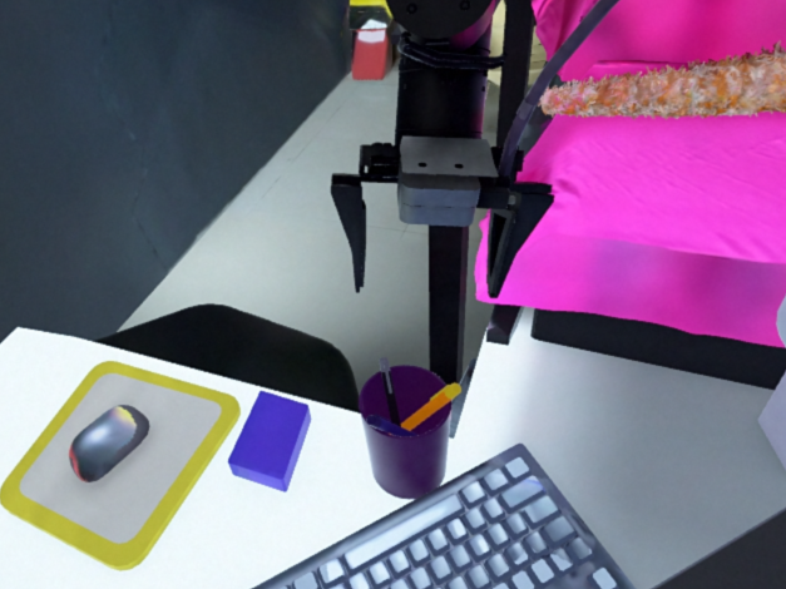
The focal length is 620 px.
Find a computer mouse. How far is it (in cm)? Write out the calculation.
Pixel: (102, 445)
Opposite edges: (91, 423), (122, 459)
Span in the image = √((122 − 91)² + (459 − 423)²) = 48 px
Physical span ≈ 5.1 cm
Depth = focal length × physical span / span in the image = 620 × 5.1 / 48 = 65.9 cm
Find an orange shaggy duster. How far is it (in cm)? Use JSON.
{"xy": [722, 78], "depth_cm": 68.5}
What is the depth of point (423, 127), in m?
0.39
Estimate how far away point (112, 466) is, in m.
0.63
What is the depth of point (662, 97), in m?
0.70
